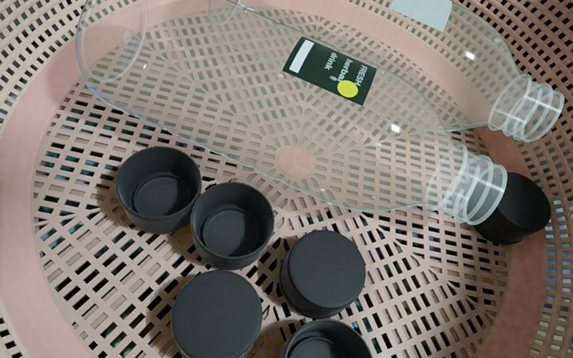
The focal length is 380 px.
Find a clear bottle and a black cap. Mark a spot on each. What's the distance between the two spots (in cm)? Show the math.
Clear bottle: at (245, 83), depth ≈ 13.8 cm
Black cap: at (149, 192), depth ≈ 16.9 cm
Difference in the image plane ≈ 6.2 cm
Depth difference = 16.9 - 13.8 = 3.1 cm
Straight-line distance = √(difference in the image plane² + depth difference²) = √(6.2² + 3.1²) = 6.9 cm
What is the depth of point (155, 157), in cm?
16.5
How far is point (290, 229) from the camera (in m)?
0.18
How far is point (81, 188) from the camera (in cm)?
16.6
